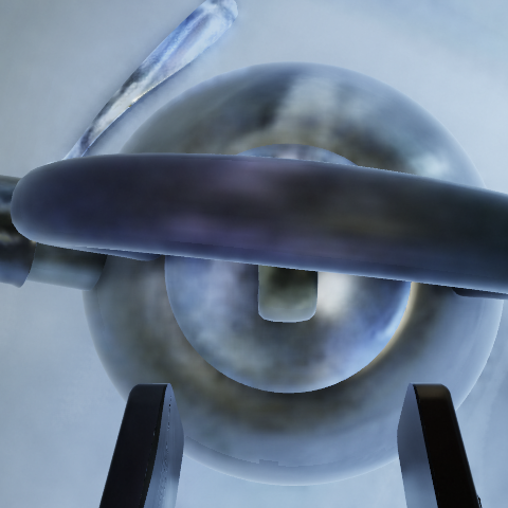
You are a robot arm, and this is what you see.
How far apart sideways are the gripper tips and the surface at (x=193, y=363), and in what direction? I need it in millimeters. That's 32 mm to the left.
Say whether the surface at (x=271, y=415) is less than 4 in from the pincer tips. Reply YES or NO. YES.
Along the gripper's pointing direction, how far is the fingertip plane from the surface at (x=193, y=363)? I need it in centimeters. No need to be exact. The surface at (x=193, y=363) is 5 cm ahead.
